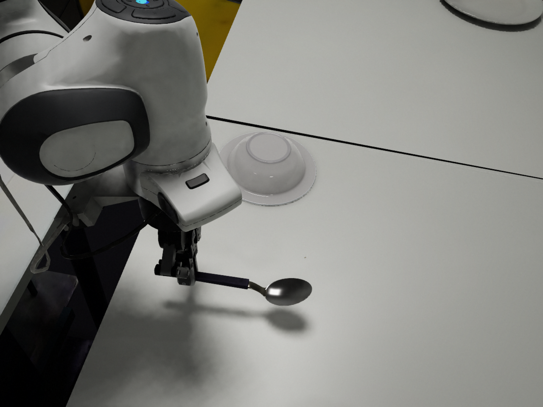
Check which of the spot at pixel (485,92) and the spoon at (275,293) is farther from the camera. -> the spot at pixel (485,92)
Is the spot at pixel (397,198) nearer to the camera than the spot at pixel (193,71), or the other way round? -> the spot at pixel (193,71)
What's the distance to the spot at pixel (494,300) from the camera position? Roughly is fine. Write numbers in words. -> seventy-one centimetres
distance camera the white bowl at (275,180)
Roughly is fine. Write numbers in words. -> seventy-eight centimetres
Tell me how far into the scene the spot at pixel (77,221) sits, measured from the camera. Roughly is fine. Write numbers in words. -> forty-seven centimetres
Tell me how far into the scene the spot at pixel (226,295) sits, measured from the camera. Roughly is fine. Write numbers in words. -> sixty-seven centimetres
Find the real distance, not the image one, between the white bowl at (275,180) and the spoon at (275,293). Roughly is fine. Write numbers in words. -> twenty-one centimetres
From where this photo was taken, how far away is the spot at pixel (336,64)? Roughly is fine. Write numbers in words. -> one hundred four centimetres
